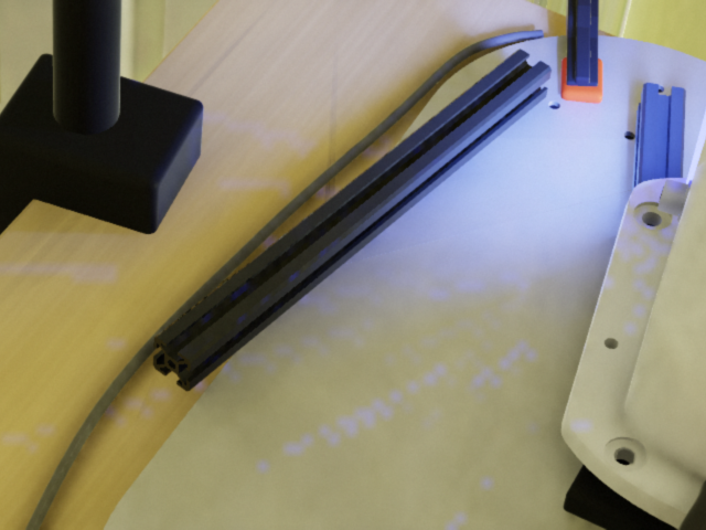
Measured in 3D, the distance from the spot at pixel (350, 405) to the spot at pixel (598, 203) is 6.7in.
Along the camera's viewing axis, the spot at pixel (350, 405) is 35.4in out.
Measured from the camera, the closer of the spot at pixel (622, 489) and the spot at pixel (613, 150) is the spot at pixel (622, 489).
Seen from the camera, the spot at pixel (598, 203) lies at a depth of 39.2in.
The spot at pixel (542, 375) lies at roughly 36.2in from the camera.
